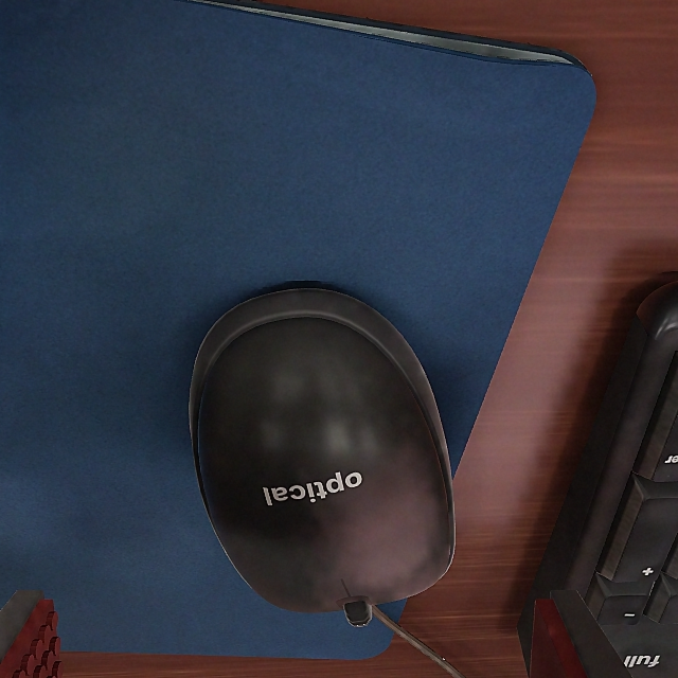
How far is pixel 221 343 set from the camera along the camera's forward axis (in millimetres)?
177

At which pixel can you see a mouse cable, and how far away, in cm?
(417, 642), 26.7 cm

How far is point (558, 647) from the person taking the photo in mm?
130

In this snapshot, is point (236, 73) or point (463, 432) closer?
point (236, 73)

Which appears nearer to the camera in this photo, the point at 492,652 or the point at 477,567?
the point at 477,567

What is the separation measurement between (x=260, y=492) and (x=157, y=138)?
0.077m

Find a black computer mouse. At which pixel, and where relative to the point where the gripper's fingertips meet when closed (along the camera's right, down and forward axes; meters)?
[331, 379], offset (0.006, -0.044, 0.011)

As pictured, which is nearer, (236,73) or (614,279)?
(236,73)

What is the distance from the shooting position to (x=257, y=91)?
0.504ft

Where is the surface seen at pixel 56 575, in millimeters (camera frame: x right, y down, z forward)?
(-85, 71, 244)

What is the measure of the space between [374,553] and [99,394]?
3.04 inches

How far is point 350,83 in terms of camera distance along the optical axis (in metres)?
0.153

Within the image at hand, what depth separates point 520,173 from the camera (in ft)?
0.552

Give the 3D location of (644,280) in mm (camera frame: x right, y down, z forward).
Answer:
(73, -14, 192)

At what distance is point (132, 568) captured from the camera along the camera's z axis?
0.800 feet

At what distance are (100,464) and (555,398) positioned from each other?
12.2 centimetres

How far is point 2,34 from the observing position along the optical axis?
0.143 m

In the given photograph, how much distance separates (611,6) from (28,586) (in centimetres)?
22.1

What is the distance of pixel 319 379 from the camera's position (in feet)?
0.559
